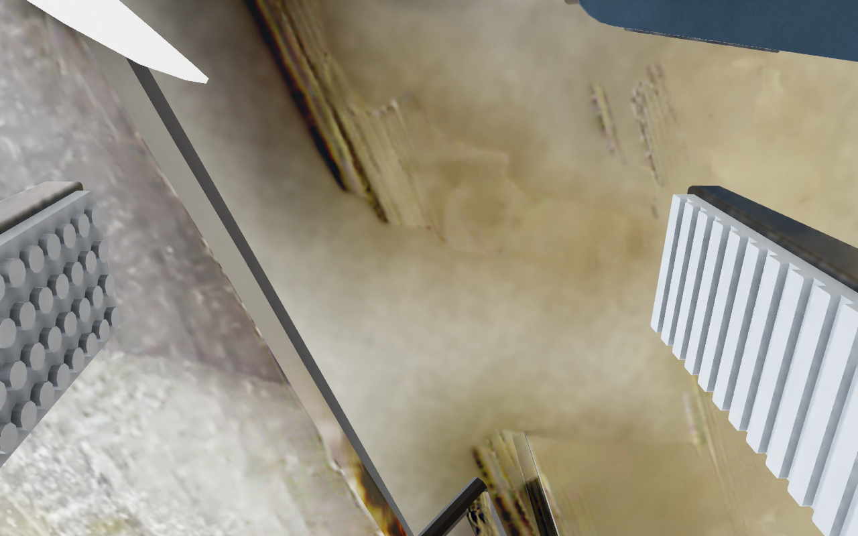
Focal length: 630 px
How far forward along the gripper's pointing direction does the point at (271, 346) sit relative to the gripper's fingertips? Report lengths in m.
About 0.091 m.
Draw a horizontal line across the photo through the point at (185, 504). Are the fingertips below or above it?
In the photo, the fingertips are above the point at (185, 504).
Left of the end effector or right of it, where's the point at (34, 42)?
Left, that's it.
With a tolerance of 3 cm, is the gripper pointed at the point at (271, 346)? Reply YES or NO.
NO
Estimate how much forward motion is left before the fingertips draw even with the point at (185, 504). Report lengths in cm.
8.9 cm more.
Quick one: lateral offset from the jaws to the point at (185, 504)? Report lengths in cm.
I'd say 8.0 cm left.
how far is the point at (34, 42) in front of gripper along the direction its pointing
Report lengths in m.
It's 0.092 m.
